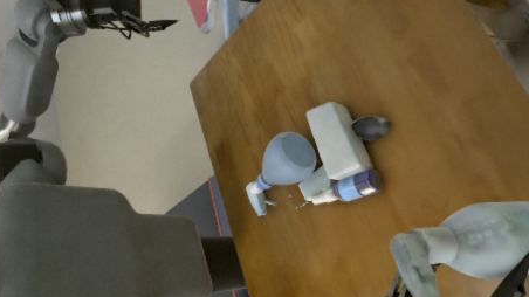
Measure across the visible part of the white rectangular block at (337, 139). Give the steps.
Actual size: about 6.6 cm
Edges: (317, 146), (355, 133)
Size in the image = sqrt((355 - 317)^2 + (146 - 133)^2) = 40 px
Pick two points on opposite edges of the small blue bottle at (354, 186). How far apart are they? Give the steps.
Actual size: about 7.5 cm
Edges: (334, 193), (380, 177)
Size in the image = sqrt((380 - 334)^2 + (193 - 177)^2) = 49 px
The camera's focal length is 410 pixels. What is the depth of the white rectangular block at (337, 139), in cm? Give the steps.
Distance from the camera = focal length * actual size / size in the image = 410 * 6.6 / 40 = 67.7 cm
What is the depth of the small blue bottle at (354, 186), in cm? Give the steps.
Distance from the camera = focal length * actual size / size in the image = 410 * 7.5 / 49 = 62.8 cm
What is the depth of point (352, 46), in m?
0.722
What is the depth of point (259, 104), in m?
0.873
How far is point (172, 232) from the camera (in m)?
0.832
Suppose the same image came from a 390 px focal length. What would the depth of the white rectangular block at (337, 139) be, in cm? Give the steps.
Distance from the camera = focal length * actual size / size in the image = 390 * 6.6 / 40 = 64.3 cm
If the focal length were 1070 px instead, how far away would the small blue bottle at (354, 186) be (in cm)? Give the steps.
Distance from the camera = focal length * actual size / size in the image = 1070 * 7.5 / 49 = 163.8 cm
